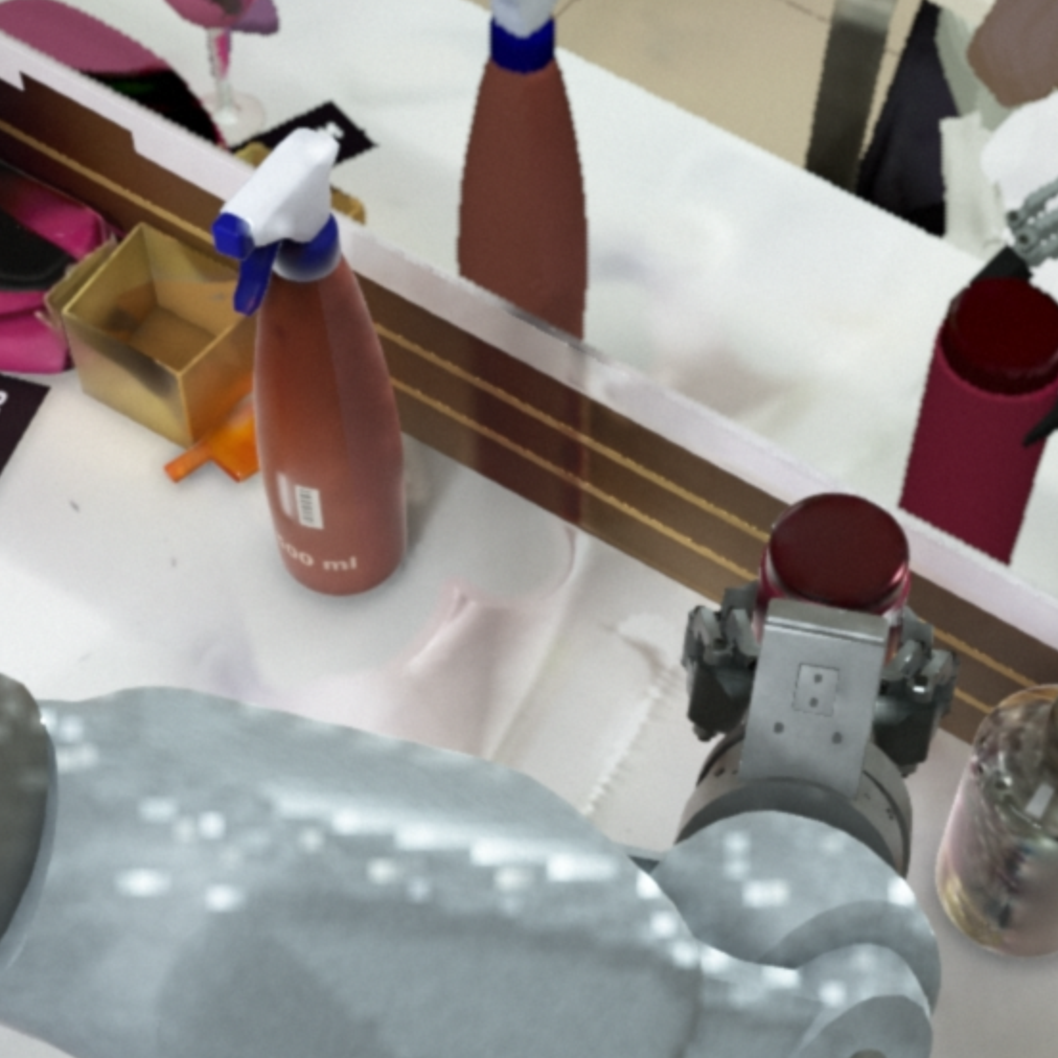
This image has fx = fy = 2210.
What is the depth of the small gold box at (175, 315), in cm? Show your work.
Real size ≈ 9.3 cm
Opposite edges: (122, 413), (208, 256)
Apparent size = √((208 - 122)² + (413 - 256)²) = 179 px
Distance from the camera = focal length × real size / apparent size = 2210 × 9.3 / 179 = 114.8 cm
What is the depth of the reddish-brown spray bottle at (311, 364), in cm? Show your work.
Real size ≈ 5.9 cm
Opposite edges: (253, 377), (383, 350)
Apparent size = √((383 - 253)² + (377 - 350)²) = 133 px
Distance from the camera = focal length × real size / apparent size = 2210 × 5.9 / 133 = 98.0 cm
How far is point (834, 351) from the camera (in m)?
0.936
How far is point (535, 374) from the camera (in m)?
1.066
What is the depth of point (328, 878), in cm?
48.8
